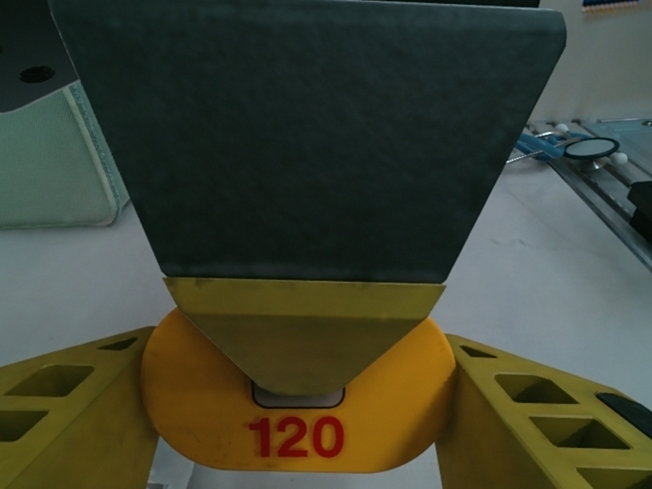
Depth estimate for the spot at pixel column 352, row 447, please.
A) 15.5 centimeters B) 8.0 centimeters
B) 8.0 centimeters
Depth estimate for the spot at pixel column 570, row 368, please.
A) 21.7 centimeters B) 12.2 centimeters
A) 21.7 centimeters
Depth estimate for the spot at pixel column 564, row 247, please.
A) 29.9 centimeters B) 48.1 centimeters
A) 29.9 centimeters
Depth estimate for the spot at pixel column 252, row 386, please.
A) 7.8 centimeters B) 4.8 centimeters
A) 7.8 centimeters
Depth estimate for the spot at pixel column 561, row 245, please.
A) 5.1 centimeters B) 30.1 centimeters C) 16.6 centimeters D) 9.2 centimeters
B) 30.1 centimeters
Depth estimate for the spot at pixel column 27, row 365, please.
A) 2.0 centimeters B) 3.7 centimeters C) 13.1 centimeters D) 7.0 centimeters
D) 7.0 centimeters
